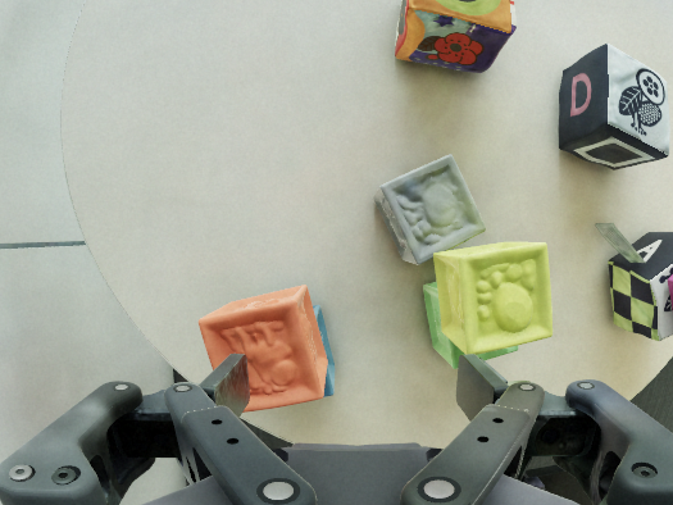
Operator: The grey block located at (439, 206) — depth? Reply in plain English.
Robot: 9 in from the camera.
Operator: Is the yellow block located at (480, 292) out past 10 in from the camera? Reply YES or NO.
Robot: NO
Operator: I'd like the distance from the camera to point (615, 209). Reply in plain English.
Robot: About 11 in.
Operator: Give me the direct distance from the orange block located at (276, 359) to the yellow block located at (480, 292). Reply in plain English.
Robot: About 4 in apart.
Operator: Of point (537, 441) and point (177, 313), which is a longer way from the camera? Reply in plain English.
Robot: Point (177, 313), I'd say.
Operator: How far does the grey block located at (439, 206) sit from the picture block located at (630, 100)? Reply in plain English.
Robot: About 7 in apart.
Operator: How far away does the orange block located at (276, 359) sit from the point where this was shot? Reply in plain English.
Robot: 7 in, roughly.
Operator: Length of the straight line joining point (537, 441) and point (573, 142)? Reply in plain English.
Robot: Straight line: 10 in.
